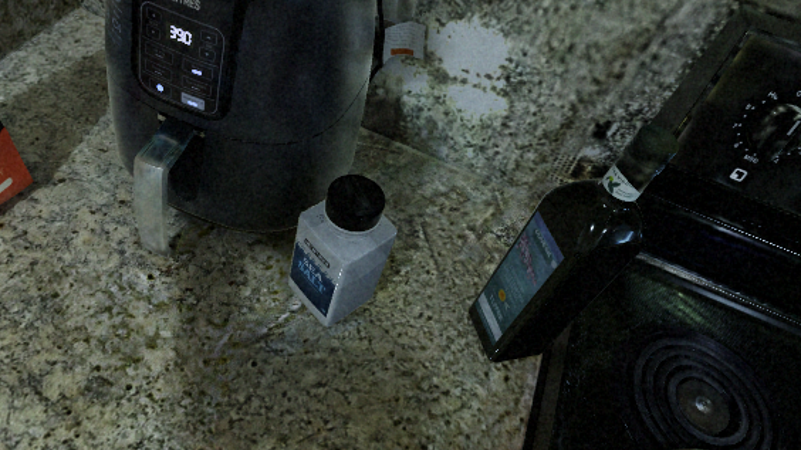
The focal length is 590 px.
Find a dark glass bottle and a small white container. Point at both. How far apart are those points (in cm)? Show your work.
Dark glass bottle: at (605, 226), depth ≈ 47.5 cm
Small white container: at (327, 257), depth ≈ 55.4 cm
Offset across the image ≈ 23.1 cm
Depth offset = 55.4 - 47.5 = 7.9 cm
Straight-line distance = √(offset across the image² + depth offset²) = √(23.1² + 7.9²) = 24.4 cm
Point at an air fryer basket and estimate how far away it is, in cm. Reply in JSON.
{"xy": [185, 172], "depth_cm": 62.4}
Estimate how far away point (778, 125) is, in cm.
52.0
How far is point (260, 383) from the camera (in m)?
0.585
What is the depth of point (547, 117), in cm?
71.6
